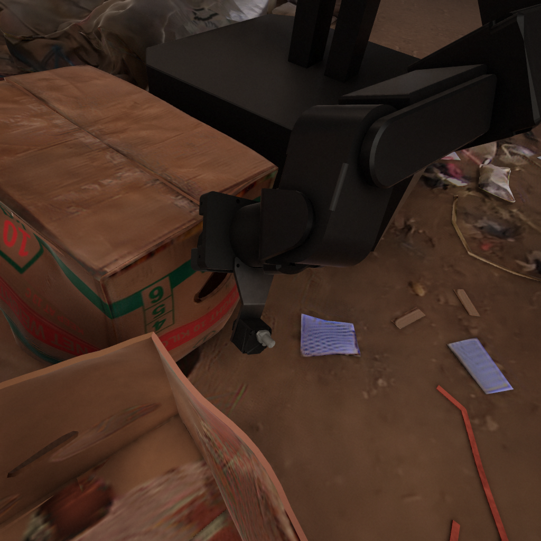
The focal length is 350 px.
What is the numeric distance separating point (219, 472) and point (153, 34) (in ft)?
3.433

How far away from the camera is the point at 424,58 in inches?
11.90

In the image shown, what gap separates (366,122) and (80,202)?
0.309 m

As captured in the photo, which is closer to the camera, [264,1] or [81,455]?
[81,455]

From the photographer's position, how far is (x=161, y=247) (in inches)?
13.70

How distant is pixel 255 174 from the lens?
1.492 ft

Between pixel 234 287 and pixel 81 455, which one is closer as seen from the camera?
pixel 81 455

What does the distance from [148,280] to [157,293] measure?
0.086ft

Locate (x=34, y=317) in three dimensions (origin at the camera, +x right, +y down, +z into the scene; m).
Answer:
(-0.288, 0.057, 0.422)

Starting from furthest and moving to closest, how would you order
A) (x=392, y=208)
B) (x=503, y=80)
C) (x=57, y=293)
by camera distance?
(x=392, y=208) → (x=57, y=293) → (x=503, y=80)

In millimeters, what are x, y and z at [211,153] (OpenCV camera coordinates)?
(-81, -160, 474)

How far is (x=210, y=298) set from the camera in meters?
0.464

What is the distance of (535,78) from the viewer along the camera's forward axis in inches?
10.03

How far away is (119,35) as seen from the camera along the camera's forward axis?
2.906 feet

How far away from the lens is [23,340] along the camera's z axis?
18.73 inches

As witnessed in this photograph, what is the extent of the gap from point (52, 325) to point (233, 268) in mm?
265

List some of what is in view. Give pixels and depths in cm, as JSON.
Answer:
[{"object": "cardboard scrap", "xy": [460, 296], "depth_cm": 72.8}, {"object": "red string", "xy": [498, 522], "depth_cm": 46.9}, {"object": "pale blue paper slip", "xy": [465, 355], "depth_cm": 63.3}, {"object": "beige strap", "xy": [466, 245], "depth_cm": 83.8}]

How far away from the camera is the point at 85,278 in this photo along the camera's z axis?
1.068ft
